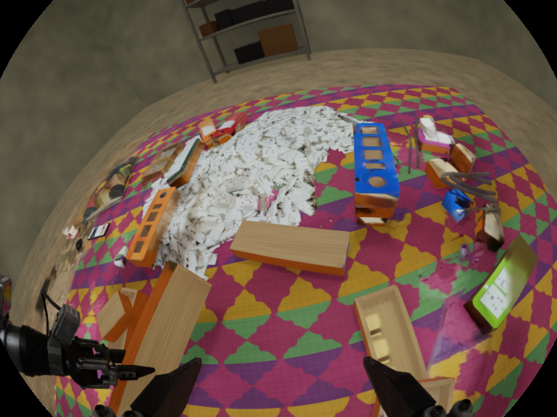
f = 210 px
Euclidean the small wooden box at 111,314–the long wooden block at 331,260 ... 20.1 inches
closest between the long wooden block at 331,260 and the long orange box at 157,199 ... the long wooden block
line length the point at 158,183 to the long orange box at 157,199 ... 10.8 inches
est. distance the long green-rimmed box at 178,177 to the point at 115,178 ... 25.0 inches
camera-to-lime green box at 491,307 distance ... 7.8 inches
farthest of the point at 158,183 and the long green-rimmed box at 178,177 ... the point at 158,183
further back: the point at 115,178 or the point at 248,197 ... the point at 115,178
